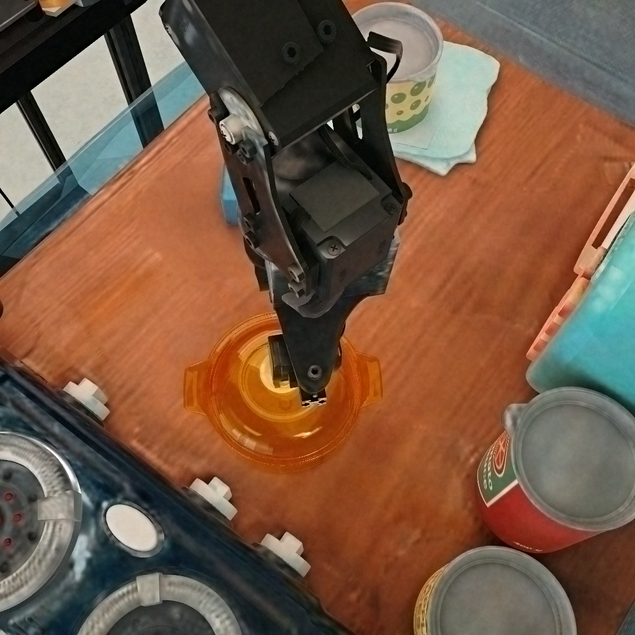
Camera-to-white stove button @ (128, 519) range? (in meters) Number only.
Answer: 0.354
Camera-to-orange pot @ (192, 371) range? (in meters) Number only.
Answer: 0.393
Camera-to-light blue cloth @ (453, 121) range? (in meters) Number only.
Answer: 0.504
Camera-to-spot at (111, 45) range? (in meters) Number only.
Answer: 0.612
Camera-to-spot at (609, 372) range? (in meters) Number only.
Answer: 0.332
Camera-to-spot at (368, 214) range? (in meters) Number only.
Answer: 0.209
